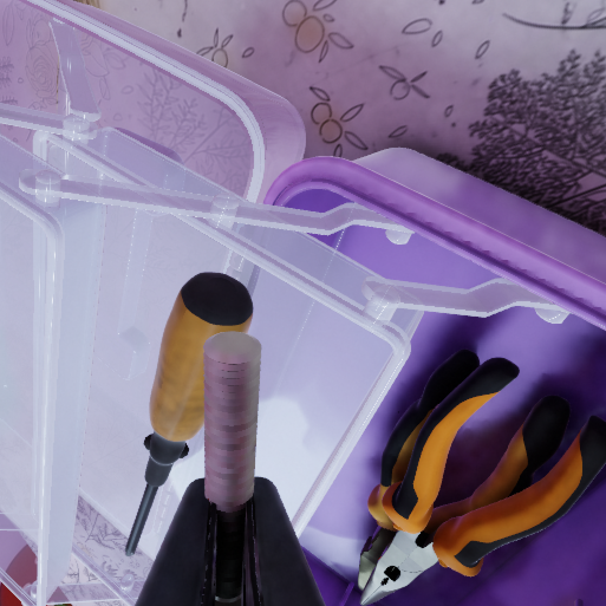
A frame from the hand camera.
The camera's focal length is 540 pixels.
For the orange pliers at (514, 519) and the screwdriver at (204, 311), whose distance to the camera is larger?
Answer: the orange pliers
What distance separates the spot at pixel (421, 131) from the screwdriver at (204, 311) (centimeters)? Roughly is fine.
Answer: around 11cm
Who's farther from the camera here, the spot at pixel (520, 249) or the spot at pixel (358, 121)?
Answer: the spot at pixel (358, 121)
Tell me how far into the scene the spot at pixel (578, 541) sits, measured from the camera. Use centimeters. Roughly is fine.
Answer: around 22cm
